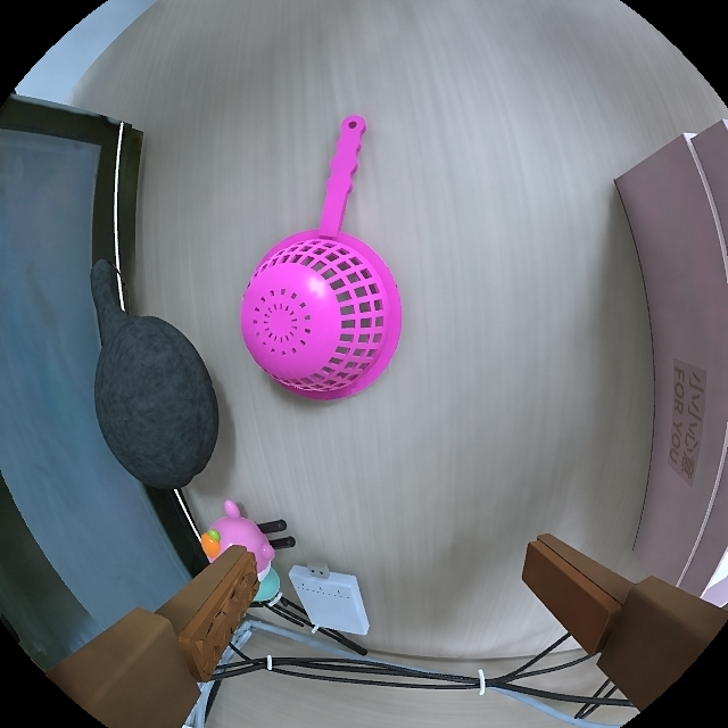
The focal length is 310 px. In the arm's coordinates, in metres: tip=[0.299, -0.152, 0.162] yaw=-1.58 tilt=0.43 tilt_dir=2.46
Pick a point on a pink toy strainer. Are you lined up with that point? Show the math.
Pink toy strainer: at (314, 358)
Where the gripper would land: (428, 442)
Offset right in the image ≈ -0.039 m
Offset up in the image ≈ 0.042 m
Image right, in the arm's axes = (cos(yaw), sin(yaw)) = (cos(-1.58), sin(-1.58)) = (-0.009, -1.000)
Image up, in the arm's axes = (-sin(yaw), cos(yaw)) = (1.000, -0.009)
Move = offset right × image right + offset up × image up = -0.039 × (-0.009, -1.000) + 0.042 × (1.000, -0.009) = (0.042, 0.039) m
Goal = tip + move = (0.299, -0.152) + (0.042, 0.039) = (0.341, -0.113) m
Length of the move = √(0.042² + 0.039²) = 0.057 m
Lined up (within 0.02 m)? 0.057 ≥ 0.02, so no
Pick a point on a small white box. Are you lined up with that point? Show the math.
Small white box: at (315, 582)
Where the gripper would land: (428, 442)
Offset right in the image ≈ -0.059 m
Offset up in the image ≈ -0.112 m
Image right, in the arm's axes = (cos(yaw), sin(yaw)) = (cos(-1.58), sin(-1.58)) = (-0.009, -1.000)
Image up, in the arm's axes = (-sin(yaw), cos(yaw)) = (1.000, -0.009)
Move = offset right × image right + offset up × image up = -0.059 × (-0.009, -1.000) + (-0.112) × (1.000, -0.009) = (-0.111, 0.060) m
Goal = tip + move = (0.299, -0.152) + (-0.111, 0.060) = (0.188, -0.092) m
Length of the move = √((-0.111)² + 0.060²) = 0.126 m
Lined up (within 0.02 m)? 0.126 ≥ 0.02, so no
